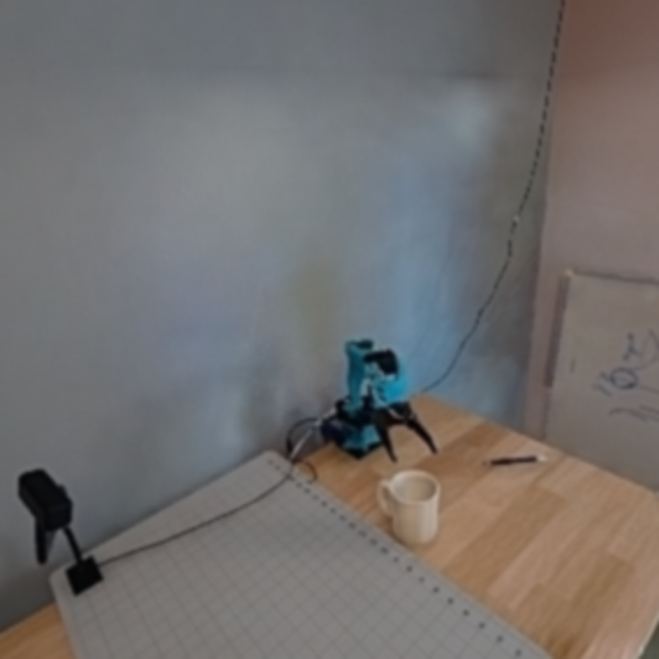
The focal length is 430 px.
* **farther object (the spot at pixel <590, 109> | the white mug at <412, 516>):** the spot at pixel <590, 109>
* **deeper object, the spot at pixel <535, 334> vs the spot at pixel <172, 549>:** the spot at pixel <535, 334>
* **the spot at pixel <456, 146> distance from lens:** 1157 mm
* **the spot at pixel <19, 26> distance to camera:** 605 mm
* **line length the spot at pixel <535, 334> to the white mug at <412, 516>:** 1172 mm
